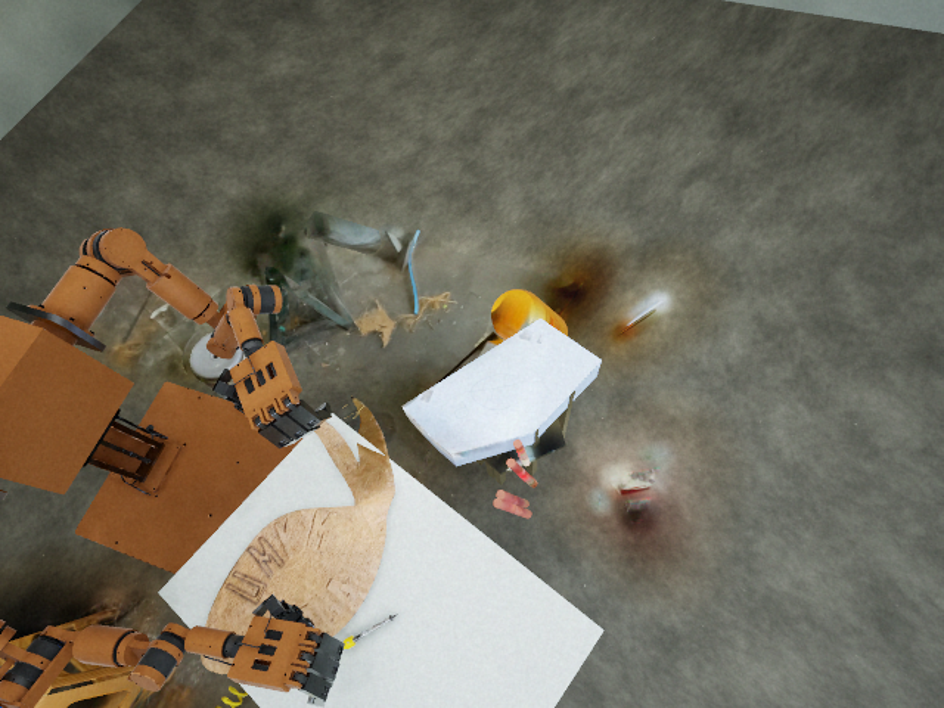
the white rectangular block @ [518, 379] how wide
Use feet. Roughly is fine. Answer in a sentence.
The width across the white rectangular block @ [518, 379] works out to 1 ft.
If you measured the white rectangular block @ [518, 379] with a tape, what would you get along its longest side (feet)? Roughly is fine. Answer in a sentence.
Lengthwise, the white rectangular block @ [518, 379] comes in at around 2 ft.
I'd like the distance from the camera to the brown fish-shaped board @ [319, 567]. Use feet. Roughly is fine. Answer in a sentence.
Measured from the camera, the brown fish-shaped board @ [319, 567] is 4 ft away.
